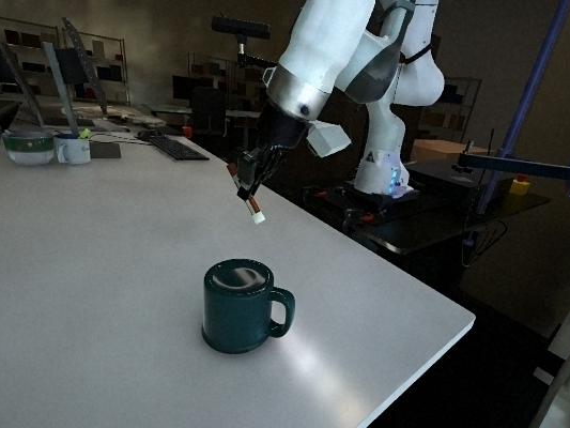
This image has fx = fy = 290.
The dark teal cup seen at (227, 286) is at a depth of 15.7 in.
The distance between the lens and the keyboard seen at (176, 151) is 56.2 in.
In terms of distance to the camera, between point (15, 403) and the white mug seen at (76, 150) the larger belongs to the white mug seen at (76, 150).
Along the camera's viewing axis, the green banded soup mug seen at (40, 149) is 41.8 in out.
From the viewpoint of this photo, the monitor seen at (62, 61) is 45.3 in away.
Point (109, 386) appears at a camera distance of 14.1 in.
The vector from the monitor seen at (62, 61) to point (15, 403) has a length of 49.1 in.
